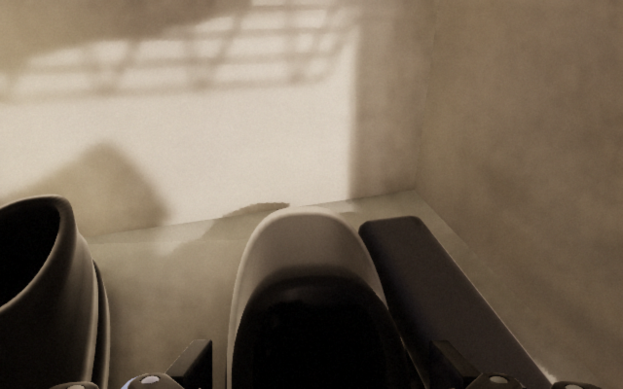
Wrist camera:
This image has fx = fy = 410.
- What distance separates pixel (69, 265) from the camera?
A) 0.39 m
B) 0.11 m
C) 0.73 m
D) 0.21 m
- D)
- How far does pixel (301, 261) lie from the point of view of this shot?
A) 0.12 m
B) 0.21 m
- B)
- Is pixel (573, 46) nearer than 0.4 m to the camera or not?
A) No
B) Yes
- B)
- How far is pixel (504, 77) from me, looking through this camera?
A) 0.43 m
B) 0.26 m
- B)
